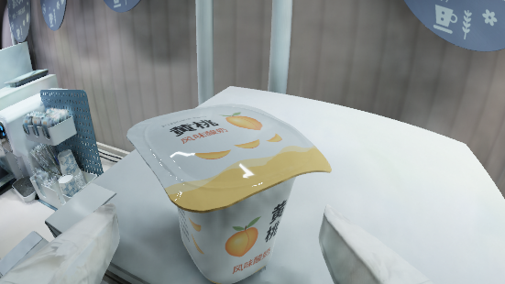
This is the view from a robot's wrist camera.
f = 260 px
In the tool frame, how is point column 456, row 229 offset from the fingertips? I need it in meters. right 0.172 meters / down 0.026 meters / forward 0.008 meters
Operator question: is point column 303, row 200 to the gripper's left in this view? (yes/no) no
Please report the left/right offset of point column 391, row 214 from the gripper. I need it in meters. right 0.116 meters
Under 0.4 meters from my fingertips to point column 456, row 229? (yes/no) yes
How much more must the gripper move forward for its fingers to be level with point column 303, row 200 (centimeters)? around 4.6 centimeters
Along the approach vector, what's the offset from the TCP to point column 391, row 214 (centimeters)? around 2.9 centimeters
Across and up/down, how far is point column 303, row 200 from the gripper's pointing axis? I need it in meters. right 0.055 meters / down 0.016 meters
